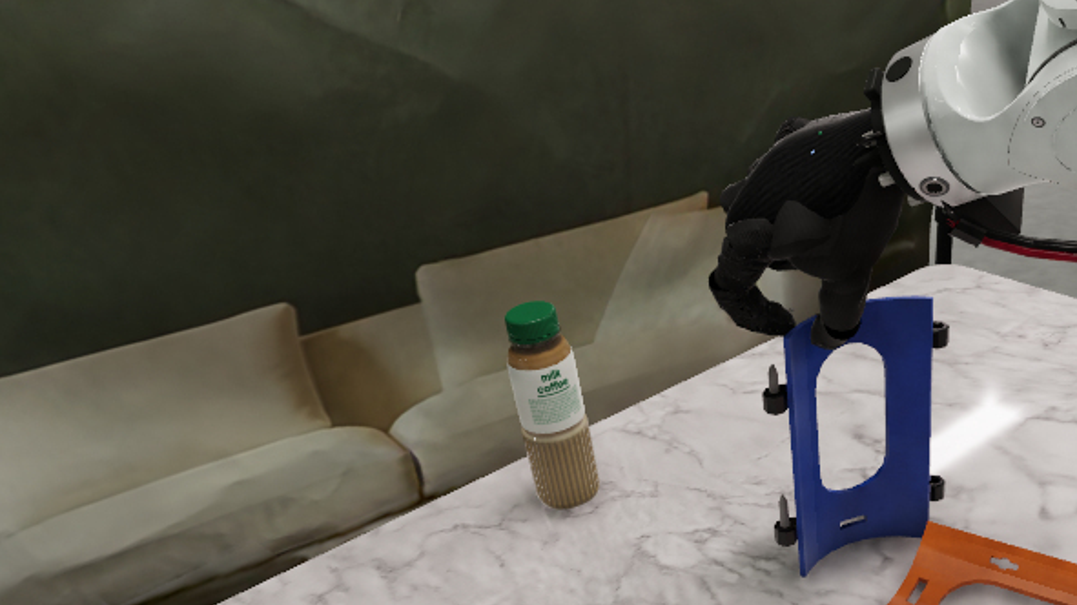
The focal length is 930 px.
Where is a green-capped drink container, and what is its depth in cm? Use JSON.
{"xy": [531, 361], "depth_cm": 69.6}
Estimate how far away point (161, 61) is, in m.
0.739
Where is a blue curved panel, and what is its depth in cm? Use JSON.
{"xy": [897, 317], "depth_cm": 57.9}
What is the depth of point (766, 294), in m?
1.126
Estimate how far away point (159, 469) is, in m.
0.901
